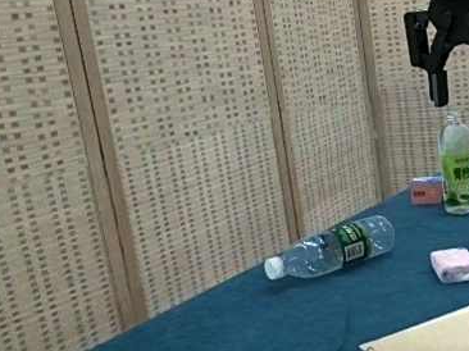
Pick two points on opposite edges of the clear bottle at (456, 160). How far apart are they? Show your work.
Physical size ≈ 19.0 cm
Edge pixels: (452, 111), (462, 213)
Size in pixels = √((462 − 452)² + (213 − 111)²) = 102 px
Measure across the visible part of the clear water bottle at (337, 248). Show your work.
Physical size ≈ 6.2 cm
Edge pixels: (331, 229), (344, 267)
Size in pixels = √((344 − 331)² + (267 − 229)²) = 40 px
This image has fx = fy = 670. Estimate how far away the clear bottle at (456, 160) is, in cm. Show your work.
Distance = focal length × physical size / size in pixels = 670 × 19.0 / 102 = 124.8 cm
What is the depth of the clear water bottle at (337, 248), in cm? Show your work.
Distance = focal length × physical size / size in pixels = 670 × 6.2 / 40 = 103.8 cm
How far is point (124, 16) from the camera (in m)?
1.202
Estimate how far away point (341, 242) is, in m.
1.024
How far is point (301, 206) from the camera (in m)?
1.649
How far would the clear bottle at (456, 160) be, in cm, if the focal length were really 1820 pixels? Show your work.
Distance = focal length × physical size / size in pixels = 1820 × 19.0 / 102 = 339.0 cm
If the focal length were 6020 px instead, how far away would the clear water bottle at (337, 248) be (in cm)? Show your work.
Distance = focal length × physical size / size in pixels = 6020 × 6.2 / 40 = 933.1 cm
